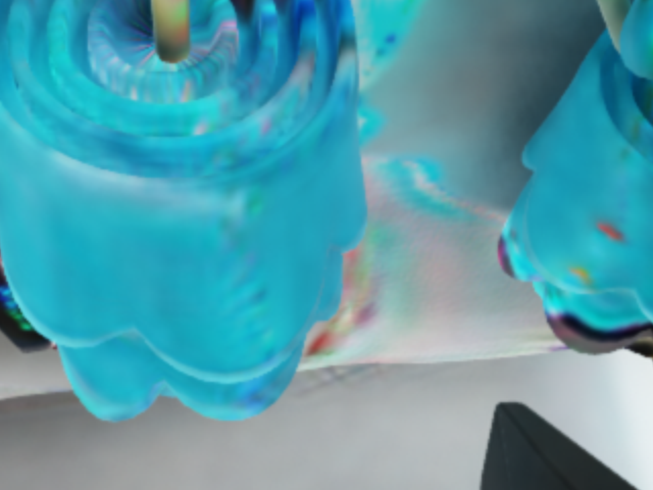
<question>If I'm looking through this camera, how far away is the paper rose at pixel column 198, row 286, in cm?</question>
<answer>11.8</answer>
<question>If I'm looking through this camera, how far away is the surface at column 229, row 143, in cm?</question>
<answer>10.8</answer>
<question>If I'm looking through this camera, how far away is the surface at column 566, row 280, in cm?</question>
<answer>17.9</answer>
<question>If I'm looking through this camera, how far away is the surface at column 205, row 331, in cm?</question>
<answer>12.4</answer>
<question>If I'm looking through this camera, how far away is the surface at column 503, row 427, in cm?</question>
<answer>11.1</answer>
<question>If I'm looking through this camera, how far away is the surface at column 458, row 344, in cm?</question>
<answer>26.4</answer>
